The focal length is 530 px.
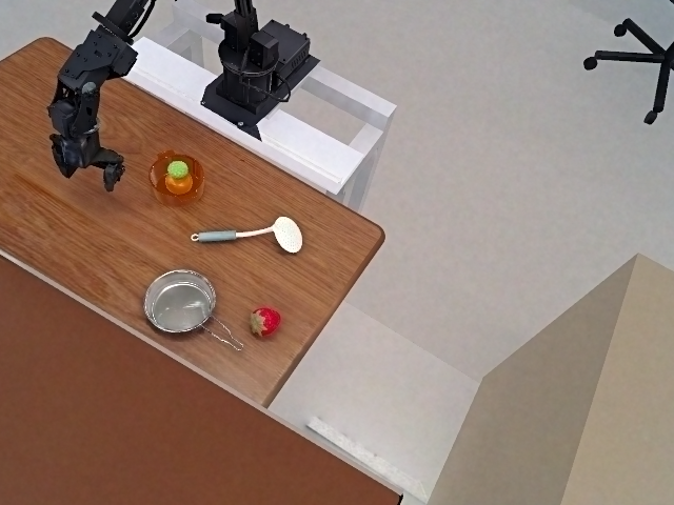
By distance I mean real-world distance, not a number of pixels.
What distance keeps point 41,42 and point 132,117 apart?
25.3cm

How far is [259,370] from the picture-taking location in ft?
2.41

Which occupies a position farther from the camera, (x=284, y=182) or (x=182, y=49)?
(x=182, y=49)

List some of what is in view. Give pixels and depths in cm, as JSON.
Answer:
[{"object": "red strawberry", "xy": [268, 317], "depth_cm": 73.2}, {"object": "silver metal pot", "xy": [164, 307], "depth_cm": 75.8}, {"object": "white skimmer", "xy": [289, 238], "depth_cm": 82.4}, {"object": "translucent amber bowl", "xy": [162, 196], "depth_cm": 82.1}]

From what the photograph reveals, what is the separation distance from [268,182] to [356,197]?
0.38m

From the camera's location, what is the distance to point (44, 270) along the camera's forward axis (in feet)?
2.49

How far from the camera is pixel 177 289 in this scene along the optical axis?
77.5 centimetres

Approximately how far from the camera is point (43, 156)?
0.86 m

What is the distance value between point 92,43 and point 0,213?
33.7 cm

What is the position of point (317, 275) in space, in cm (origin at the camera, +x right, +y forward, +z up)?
(-3.1, 82.5, -3.5)

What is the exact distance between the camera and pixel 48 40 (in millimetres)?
994

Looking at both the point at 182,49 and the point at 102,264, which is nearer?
the point at 102,264

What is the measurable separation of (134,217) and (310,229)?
0.906 ft

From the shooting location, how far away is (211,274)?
798 millimetres

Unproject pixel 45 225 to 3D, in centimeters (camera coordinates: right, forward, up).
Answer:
(-43.8, 79.7, 4.0)

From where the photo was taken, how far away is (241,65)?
87.9 cm

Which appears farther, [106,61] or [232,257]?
[232,257]

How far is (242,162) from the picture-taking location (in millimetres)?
916
